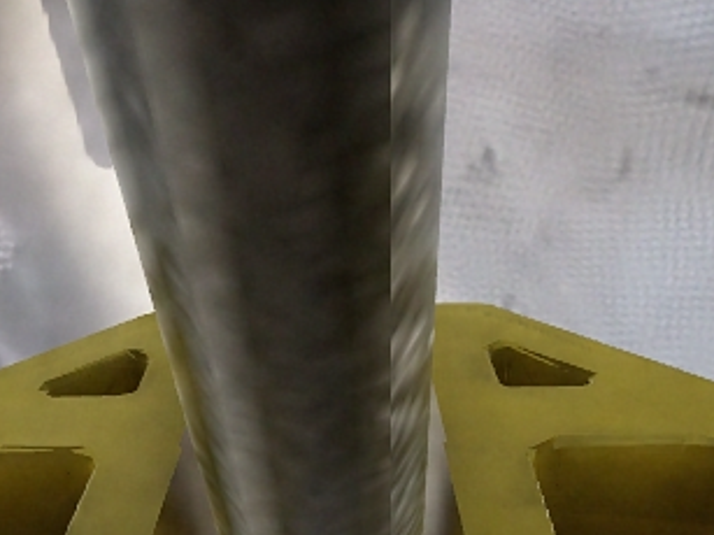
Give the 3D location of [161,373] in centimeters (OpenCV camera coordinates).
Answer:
(-1.1, 0.6, 8.6)

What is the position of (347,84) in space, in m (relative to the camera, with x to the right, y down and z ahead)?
(0.000, -0.005, 0.042)

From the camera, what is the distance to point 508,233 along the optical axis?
0.340 metres

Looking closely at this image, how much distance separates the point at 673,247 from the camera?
1.115ft

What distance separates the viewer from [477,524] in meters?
0.069

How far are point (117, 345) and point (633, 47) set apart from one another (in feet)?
0.846

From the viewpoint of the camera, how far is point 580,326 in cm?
34.5

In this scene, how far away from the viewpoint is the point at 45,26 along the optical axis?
345 millimetres

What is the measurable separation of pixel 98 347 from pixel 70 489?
12mm

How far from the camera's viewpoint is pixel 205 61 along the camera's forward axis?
41 millimetres

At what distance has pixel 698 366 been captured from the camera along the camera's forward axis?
0.346m

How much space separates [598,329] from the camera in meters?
0.345

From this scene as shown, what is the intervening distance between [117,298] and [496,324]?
0.270m

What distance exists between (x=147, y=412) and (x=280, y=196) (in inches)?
1.47

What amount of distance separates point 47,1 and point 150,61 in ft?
1.035

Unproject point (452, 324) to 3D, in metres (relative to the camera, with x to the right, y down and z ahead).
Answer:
(0.006, 0.003, 0.091)

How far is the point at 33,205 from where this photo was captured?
35.0cm
